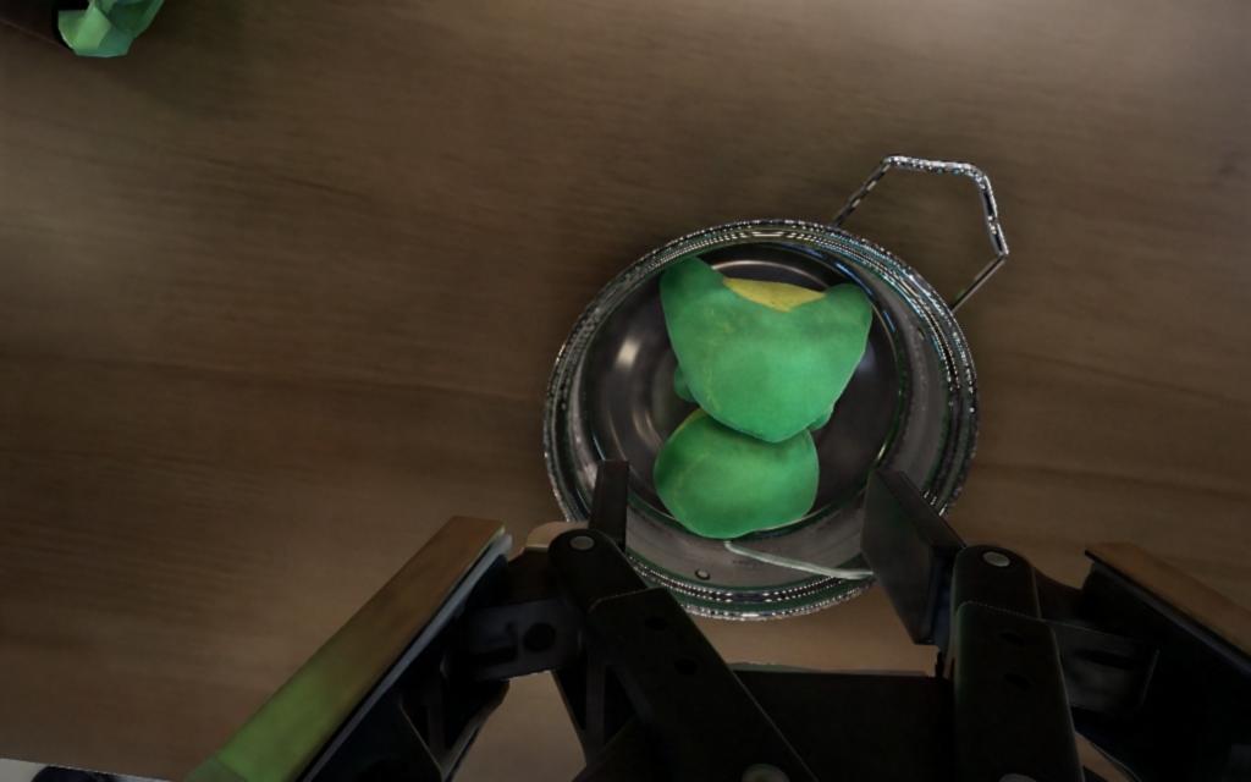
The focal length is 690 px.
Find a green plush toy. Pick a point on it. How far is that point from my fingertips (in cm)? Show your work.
Where the fingertips would meet: at (743, 494), depth ≈ 16.9 cm
Green plush toy: at (756, 435), depth ≈ 15.7 cm
Ahead = object depth - fingertip depth = 15.7 - 16.9 = -1.2 cm
Right of the fingertips ≈ 0.1 cm
Down from the fingertips ≈ -1.5 cm
Total distance = √(ahead² + right² + down²) = √((-1.2)² + 0.1² + (-1.5)²) = 1.9 cm
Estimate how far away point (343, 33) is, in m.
0.16
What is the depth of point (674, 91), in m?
0.16
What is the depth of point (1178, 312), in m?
0.18
